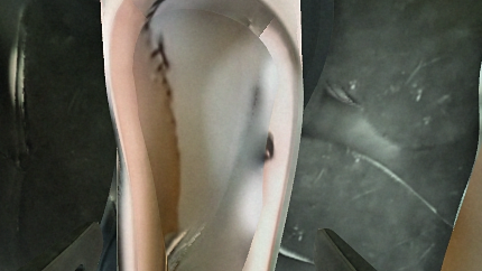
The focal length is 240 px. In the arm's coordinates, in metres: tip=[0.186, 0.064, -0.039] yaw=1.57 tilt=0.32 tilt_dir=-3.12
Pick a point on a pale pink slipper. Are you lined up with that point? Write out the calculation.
Pale pink slipper: pixel (196, 68)
Where the gripper would land: (210, 201)
Error right in the picture ~ -0.008 m
Error up in the picture ~ 0.068 m
Picture right, in the arm's axes = (cos(yaw), sin(yaw)) = (cos(1.57), sin(1.57)) = (0.001, 1.000)
Picture up, in the arm's axes = (-sin(yaw), cos(yaw)) = (-1.000, 0.001)
Move = error right * picture right + error up * picture up = -0.008 * (0.001, 1.000) + 0.068 * (-1.000, 0.001) = (-0.068, -0.008) m
New position = tip + move = (0.186, 0.064) + (-0.068, -0.008) = (0.118, 0.056) m
Distance to move = sqrt((-0.068)**2 + (-0.008)**2) = 0.068 m
Lined up (within 0.02 m)? 0.068 >= 0.02, so no
